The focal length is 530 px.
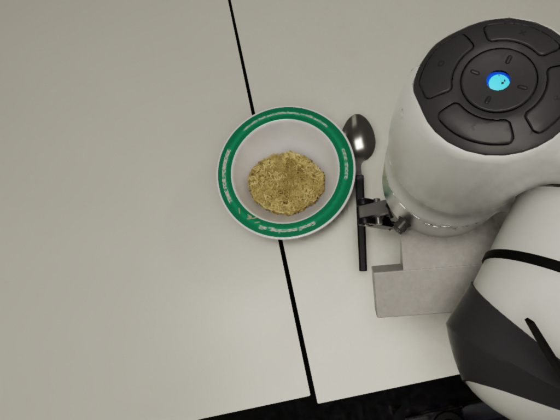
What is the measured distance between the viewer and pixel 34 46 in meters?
0.78

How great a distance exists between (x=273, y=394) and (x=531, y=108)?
47.2 centimetres

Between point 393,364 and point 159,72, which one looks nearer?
point 393,364

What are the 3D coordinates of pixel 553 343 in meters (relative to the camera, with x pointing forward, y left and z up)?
(0.233, -0.121, -0.059)

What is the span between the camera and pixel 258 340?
24.69 inches

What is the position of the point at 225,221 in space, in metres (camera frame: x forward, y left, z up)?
(0.669, 0.069, -0.015)

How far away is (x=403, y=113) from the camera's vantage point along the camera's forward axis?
26.7 centimetres

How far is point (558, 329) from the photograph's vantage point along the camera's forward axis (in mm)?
235

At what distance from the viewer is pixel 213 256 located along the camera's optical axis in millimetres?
661

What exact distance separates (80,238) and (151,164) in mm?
134

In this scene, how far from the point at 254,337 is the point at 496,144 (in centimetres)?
45.4

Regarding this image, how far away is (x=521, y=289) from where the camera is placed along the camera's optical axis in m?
0.26

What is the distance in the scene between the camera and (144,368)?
2.095ft

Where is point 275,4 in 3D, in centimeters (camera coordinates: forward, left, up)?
(73.7, 0.6, 28.7)

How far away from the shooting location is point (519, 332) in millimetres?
245

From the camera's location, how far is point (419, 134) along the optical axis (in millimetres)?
251

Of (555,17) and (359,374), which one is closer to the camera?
(359,374)

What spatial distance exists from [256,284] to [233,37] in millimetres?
344

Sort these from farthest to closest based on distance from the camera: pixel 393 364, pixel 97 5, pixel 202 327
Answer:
pixel 97 5 → pixel 202 327 → pixel 393 364

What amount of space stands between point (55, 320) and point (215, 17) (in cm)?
46.1

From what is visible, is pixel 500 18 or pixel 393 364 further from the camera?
pixel 393 364

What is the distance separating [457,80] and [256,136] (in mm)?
425

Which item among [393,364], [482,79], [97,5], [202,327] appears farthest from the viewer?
[97,5]
